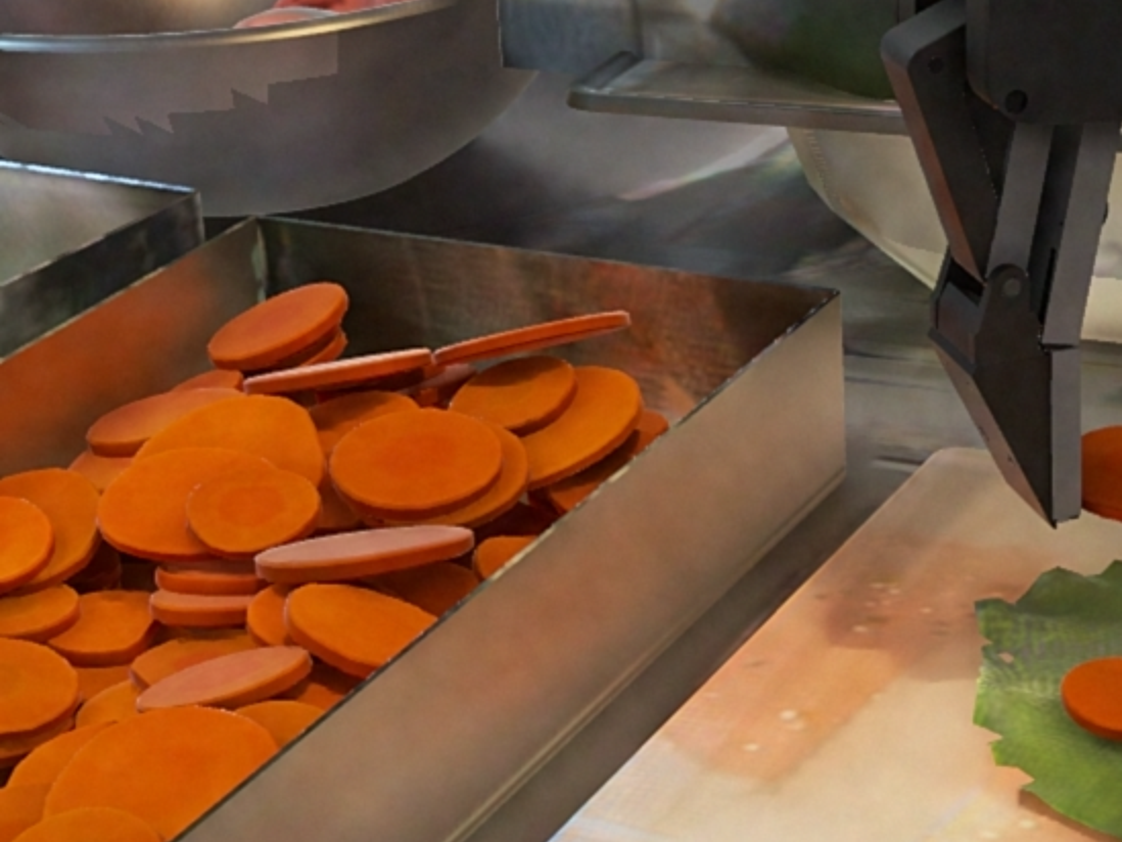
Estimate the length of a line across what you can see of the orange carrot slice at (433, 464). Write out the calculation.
Physical span ≈ 3.9 cm
Endpoints: (329, 464), (504, 464)
Apparent span = 504 - 329 = 175 px
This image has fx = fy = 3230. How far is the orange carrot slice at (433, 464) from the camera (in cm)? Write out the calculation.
Distance = focal length * physical span / apparent span = 3230 * 3.9 / 175 = 72.0 cm
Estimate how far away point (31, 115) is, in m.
0.920
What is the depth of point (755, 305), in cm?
77.5
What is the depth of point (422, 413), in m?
0.728
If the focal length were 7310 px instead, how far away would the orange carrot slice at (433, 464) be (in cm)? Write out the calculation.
Distance = focal length * physical span / apparent span = 7310 * 3.9 / 175 = 162.9 cm
